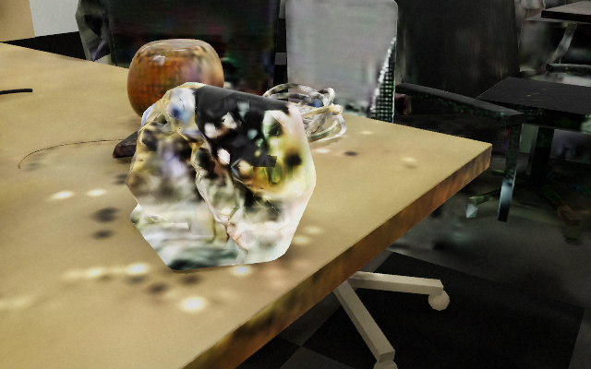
Estimate depth: the surface at 173,56. Roughly is fine. Tell me briefly. Answer: 61 cm from the camera.
How far into the scene is the crumpled wrapper at 236,162, counting from the camera? Roughly is fine. Tell me briefly. Answer: It's 32 cm away.
The surface at 274,342 vs the surface at 227,157: is the first one nearer the camera? (Y/N) Answer: N
Hey, which is nearer the camera, the surface at 160,59 or the surface at 281,218? Tell me briefly. Answer: That's the surface at 281,218.
